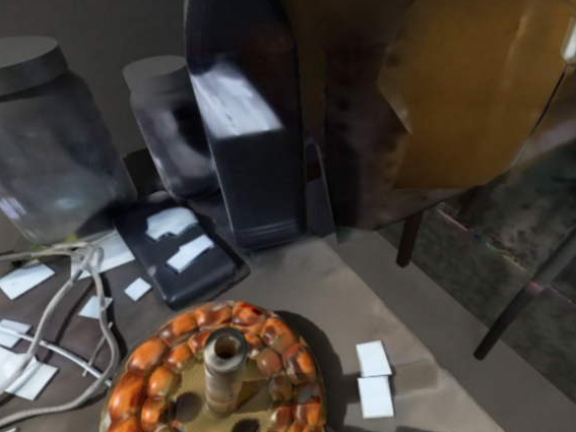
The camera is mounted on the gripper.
(1) between the grey looped cord at [87, 394] and the big dusty jar at [86, 182] which is further from camera
Solution: the big dusty jar
(2) How far from the camera would you say point [505, 77] is?
Solution: roughly 36.6 cm
(3) If you measured from the camera, would the tall black container at [258, 100] or the black plastic case at [128, 226] be closer?
Solution: the tall black container
(4) Looking at this photo, is point [34, 389] farther from the camera than the white rectangular slip at [20, 282]? Return a boolean.
Solution: false
(5) Is point [73, 75] in excess of 19 cm from the lens? Return a boolean.
Solution: true
